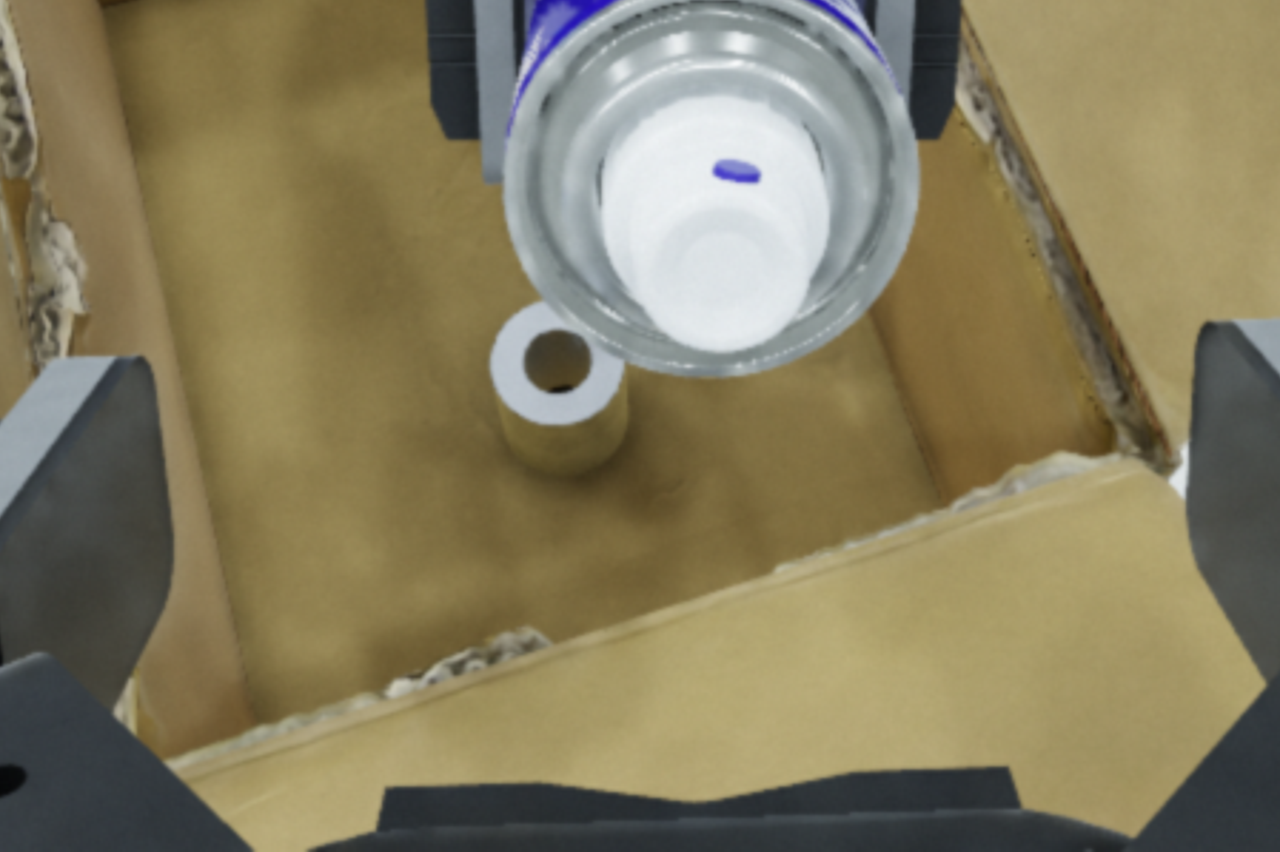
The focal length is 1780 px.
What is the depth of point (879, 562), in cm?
37.3
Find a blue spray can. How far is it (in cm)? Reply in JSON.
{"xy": [674, 106], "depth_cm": 18.0}
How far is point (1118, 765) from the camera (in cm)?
29.4
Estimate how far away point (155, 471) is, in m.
0.145
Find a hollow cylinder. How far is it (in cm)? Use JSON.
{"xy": [534, 369], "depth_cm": 52.6}
